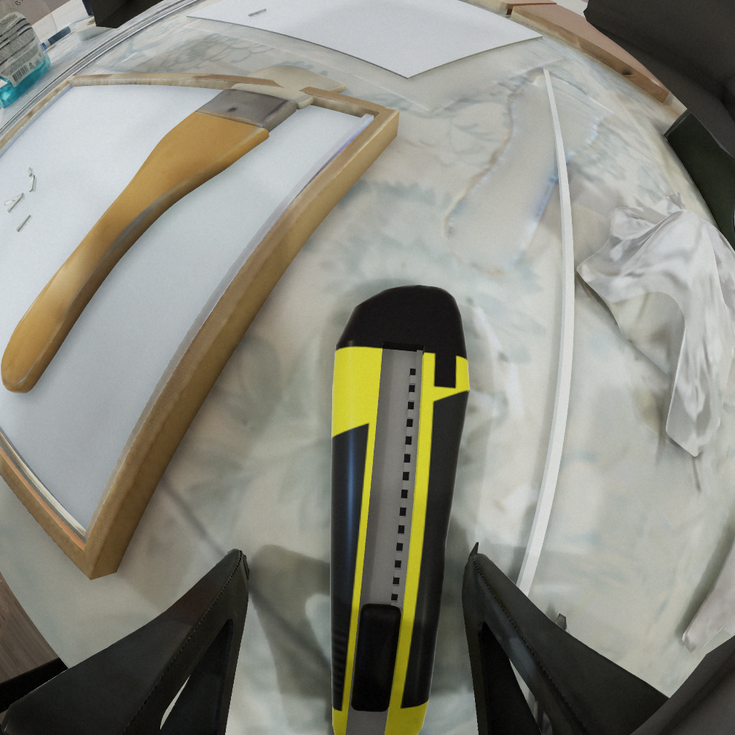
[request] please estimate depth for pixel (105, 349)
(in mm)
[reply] Estimated at 103 mm.
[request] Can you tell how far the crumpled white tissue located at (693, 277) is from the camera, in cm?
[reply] Close to 7.9 cm.
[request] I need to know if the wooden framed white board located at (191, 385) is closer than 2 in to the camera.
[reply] no
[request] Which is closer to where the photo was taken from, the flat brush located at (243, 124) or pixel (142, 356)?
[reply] pixel (142, 356)
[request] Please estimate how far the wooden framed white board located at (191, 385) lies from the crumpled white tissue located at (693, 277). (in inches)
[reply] roughly 6.2 in
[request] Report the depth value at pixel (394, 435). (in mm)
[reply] Depth: 93 mm.
